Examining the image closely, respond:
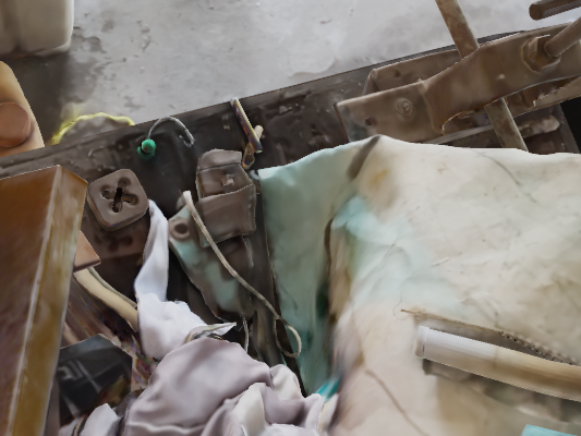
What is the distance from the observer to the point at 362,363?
0.530 metres

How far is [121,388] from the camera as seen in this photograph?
1.898ft

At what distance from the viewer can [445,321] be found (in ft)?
1.676

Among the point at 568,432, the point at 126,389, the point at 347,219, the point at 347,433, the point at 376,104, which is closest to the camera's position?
the point at 568,432

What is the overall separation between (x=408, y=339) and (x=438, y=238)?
0.088 meters

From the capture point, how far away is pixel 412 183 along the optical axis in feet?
1.949

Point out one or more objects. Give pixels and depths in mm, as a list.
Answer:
- small thin rods (242, 117): 707 mm
- long rectangular bar (19, 274): 510 mm
- beige cylinder (430, 341): 481 mm
- white cloth strip (178, 327): 572 mm

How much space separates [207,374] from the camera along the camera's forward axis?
514 mm

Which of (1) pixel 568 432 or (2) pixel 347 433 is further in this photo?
(2) pixel 347 433

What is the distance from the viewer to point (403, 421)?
0.490m

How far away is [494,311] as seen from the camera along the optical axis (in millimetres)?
508

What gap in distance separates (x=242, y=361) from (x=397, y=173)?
0.210 meters

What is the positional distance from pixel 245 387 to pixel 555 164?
11.73 inches

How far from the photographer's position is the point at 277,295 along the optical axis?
67.7 centimetres

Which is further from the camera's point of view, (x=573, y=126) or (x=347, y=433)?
(x=573, y=126)

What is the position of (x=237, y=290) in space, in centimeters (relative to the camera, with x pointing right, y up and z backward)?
(-5.0, -6.8, -65.9)

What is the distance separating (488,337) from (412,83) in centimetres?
30.5

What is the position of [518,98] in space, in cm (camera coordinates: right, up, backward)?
(23.4, 12.3, -72.6)
